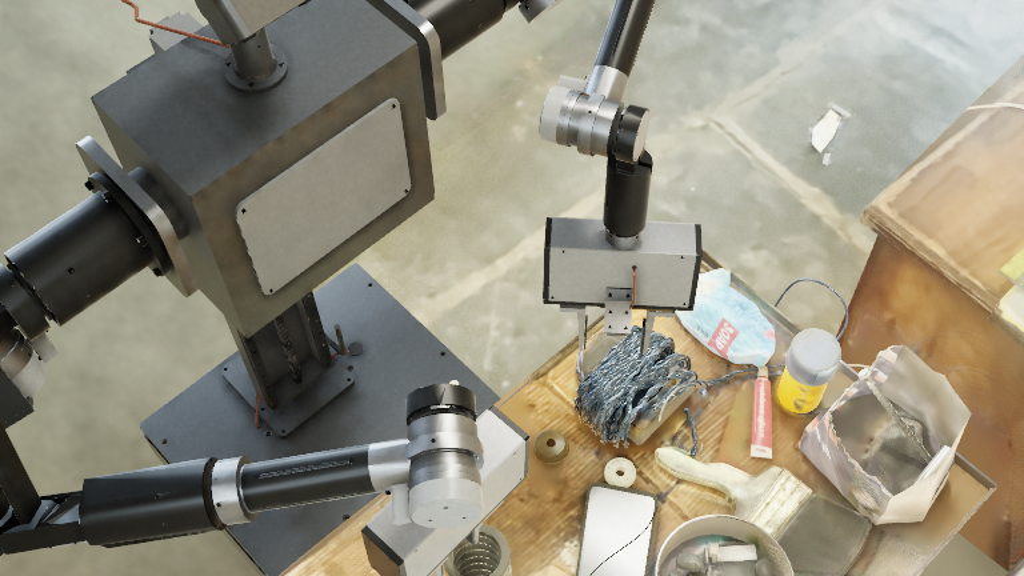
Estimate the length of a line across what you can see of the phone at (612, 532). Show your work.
Actual size ≈ 7.8 cm
Opposite edges: (582, 528), (651, 538)
Size in pixels = √((651 - 582)² + (538 - 528)²) = 70 px
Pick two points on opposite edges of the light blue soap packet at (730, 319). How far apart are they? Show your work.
Actual size ≈ 8.3 cm
Opposite edges: (702, 342), (754, 302)
Size in pixels = √((754 - 702)² + (342 - 302)²) = 66 px
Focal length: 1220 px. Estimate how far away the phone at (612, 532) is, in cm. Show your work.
Depth = focal length × actual size / size in pixels = 1220 × 7.8 / 70 = 135.9 cm
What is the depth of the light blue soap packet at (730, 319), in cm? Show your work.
Depth = focal length × actual size / size in pixels = 1220 × 8.3 / 66 = 153.4 cm
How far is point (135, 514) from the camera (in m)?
0.861
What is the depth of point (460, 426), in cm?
84.9
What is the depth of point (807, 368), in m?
1.371
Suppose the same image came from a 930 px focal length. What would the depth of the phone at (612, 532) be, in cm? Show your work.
Depth = focal length × actual size / size in pixels = 930 × 7.8 / 70 = 103.6 cm
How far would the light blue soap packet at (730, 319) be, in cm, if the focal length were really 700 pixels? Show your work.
Depth = focal length × actual size / size in pixels = 700 × 8.3 / 66 = 88.0 cm
